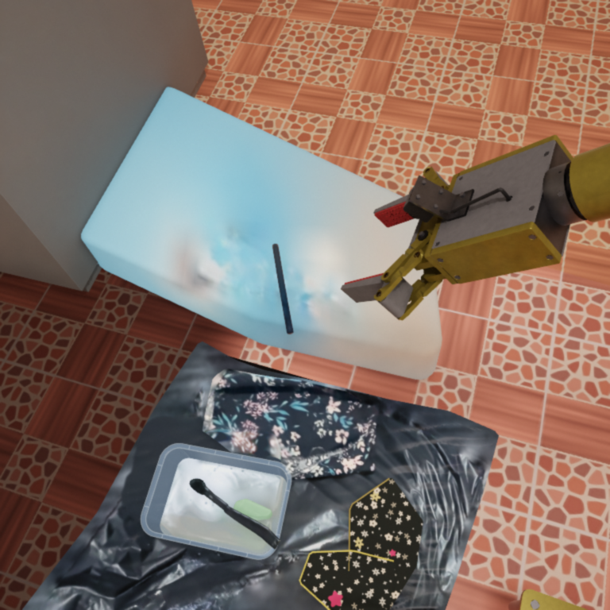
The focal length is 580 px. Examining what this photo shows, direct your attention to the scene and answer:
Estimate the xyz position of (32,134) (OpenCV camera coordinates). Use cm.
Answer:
(-57.0, -35.6, 121.0)

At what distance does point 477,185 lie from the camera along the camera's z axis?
460 mm

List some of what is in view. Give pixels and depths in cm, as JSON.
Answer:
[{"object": "black brush", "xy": [273, 538], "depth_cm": 76.3}, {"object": "black floral cloth", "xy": [382, 558], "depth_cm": 79.3}, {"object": "dark floral cloth", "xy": [283, 432], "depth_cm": 89.5}]

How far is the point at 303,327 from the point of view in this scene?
126.5 cm

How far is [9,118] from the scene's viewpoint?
1144mm

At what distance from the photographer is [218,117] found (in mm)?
1600

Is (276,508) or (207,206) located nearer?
(276,508)

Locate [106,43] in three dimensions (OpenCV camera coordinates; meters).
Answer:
(-0.472, -0.623, 1.380)

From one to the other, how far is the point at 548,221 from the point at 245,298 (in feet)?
3.130

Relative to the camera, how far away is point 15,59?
112.5 cm

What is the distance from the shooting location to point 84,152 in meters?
1.387

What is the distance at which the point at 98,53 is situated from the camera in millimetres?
1360

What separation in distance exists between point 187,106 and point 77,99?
37.2cm

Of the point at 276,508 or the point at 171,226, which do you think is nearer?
the point at 276,508

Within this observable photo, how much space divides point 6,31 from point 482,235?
107.0cm

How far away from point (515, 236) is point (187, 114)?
4.567 feet

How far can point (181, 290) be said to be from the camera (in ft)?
4.523

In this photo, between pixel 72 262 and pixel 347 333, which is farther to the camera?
pixel 72 262
